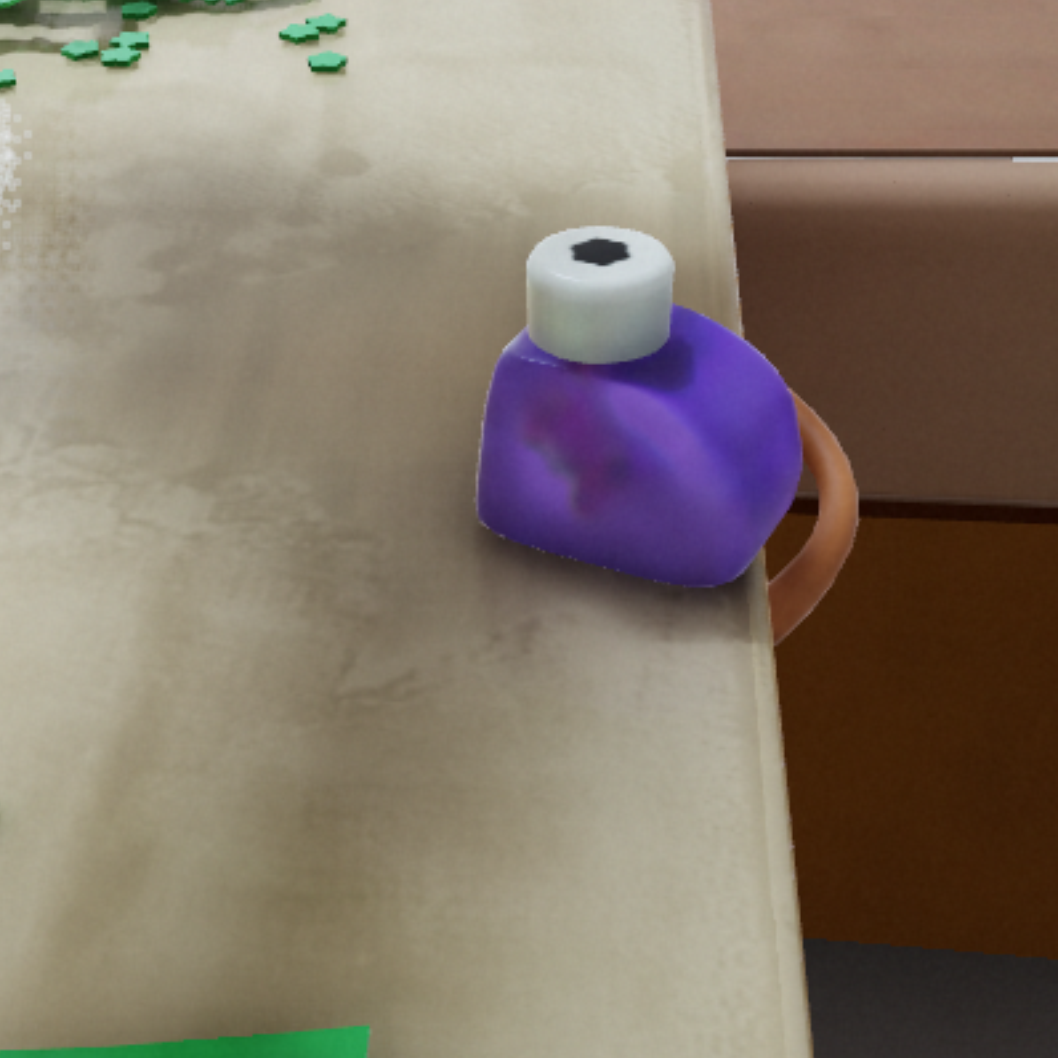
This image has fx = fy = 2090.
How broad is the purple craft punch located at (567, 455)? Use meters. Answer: 0.035 m
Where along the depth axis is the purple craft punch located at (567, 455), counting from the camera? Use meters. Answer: 0.223 m
